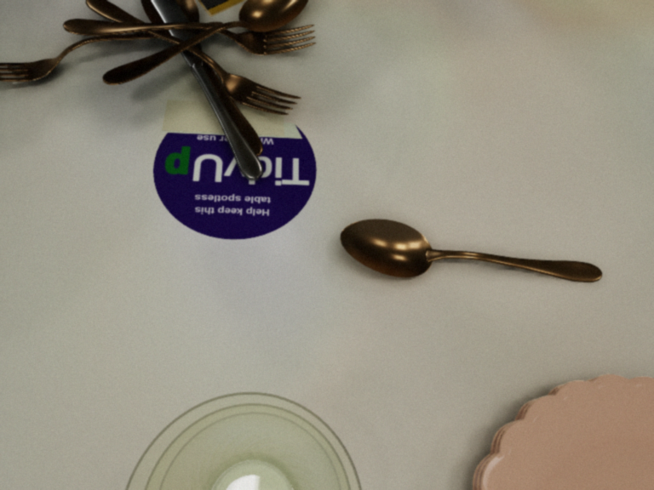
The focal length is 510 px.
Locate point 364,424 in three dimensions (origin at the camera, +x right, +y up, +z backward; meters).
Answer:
(0.024, -0.115, -0.328)

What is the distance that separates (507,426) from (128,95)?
369 mm

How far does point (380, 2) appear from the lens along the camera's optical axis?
48.6 centimetres

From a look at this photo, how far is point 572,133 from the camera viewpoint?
444 mm

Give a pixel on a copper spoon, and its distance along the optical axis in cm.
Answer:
(249, 15), 45.5 cm

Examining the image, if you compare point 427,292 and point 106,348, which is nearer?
point 106,348

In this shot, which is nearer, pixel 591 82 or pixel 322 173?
pixel 322 173

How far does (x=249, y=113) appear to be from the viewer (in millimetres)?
418

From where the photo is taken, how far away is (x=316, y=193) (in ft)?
1.293

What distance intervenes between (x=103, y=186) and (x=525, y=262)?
0.317 m

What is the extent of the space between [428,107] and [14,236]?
33.4 cm

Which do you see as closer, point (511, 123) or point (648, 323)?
point (648, 323)

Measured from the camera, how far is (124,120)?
404 millimetres

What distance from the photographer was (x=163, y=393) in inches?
12.74

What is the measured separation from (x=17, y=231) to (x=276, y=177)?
186 mm

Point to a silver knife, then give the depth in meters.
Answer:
(236, 141), 0.396 meters

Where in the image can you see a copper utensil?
(91, 28)

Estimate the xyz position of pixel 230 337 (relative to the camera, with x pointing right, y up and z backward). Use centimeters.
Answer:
(-6.4, -6.2, -34.2)

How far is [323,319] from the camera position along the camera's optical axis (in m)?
0.354

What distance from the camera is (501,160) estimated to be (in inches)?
16.72
